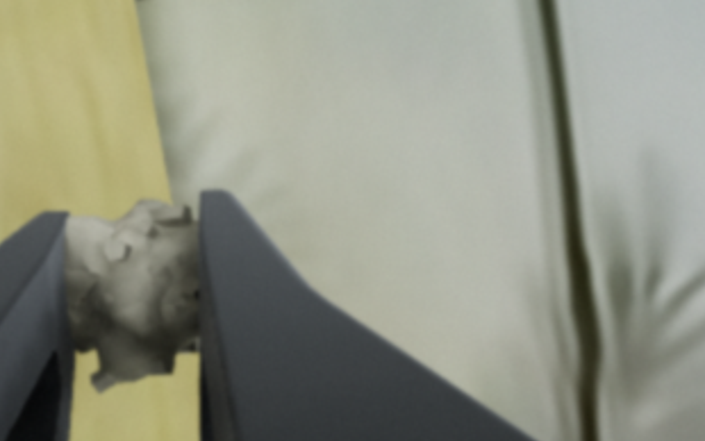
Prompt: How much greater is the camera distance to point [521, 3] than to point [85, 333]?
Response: about 21.6 centimeters

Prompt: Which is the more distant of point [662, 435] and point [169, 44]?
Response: point [169, 44]

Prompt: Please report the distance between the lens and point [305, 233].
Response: about 43.6 centimeters

